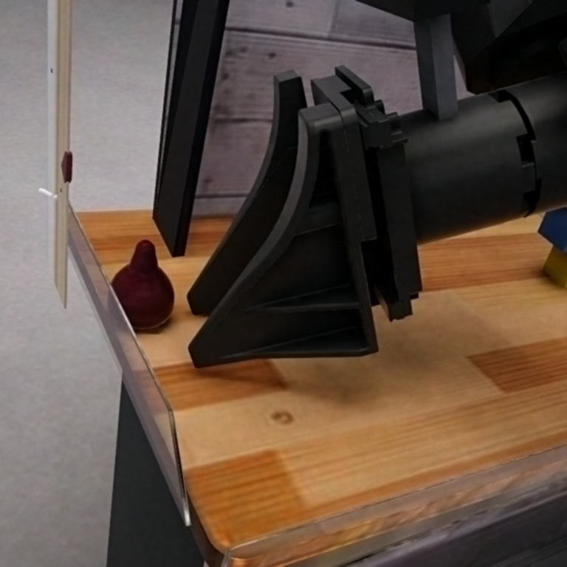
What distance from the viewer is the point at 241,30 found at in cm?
35.5

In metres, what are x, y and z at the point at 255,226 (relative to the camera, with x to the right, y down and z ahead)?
(-0.014, -0.027, 0.303)

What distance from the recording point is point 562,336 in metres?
0.375

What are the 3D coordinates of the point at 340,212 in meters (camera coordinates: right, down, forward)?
(0.021, -0.026, 0.236)

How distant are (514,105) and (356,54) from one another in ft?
0.543

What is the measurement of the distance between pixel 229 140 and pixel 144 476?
0.238 metres

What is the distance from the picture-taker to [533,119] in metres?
0.252

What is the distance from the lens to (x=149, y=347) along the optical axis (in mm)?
292

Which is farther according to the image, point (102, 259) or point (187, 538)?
point (187, 538)

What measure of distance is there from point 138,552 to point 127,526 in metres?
0.029

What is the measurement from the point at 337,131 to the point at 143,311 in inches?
5.10

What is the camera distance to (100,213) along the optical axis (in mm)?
392

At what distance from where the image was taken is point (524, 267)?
0.446 metres

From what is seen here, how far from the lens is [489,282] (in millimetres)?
416

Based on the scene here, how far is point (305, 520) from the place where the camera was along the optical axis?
0.227m

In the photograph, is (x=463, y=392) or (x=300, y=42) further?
(x=300, y=42)

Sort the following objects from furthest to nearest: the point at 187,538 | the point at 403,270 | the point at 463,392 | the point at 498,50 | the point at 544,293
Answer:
1. the point at 544,293
2. the point at 187,538
3. the point at 463,392
4. the point at 498,50
5. the point at 403,270

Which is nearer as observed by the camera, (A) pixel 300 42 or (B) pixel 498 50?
(B) pixel 498 50

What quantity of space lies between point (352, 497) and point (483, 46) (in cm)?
19.7

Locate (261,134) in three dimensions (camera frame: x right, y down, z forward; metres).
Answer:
(-0.014, -0.093, 0.397)

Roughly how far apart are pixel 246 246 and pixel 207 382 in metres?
0.069

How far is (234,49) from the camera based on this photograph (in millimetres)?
359

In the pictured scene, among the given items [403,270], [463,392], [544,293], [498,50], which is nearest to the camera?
[403,270]
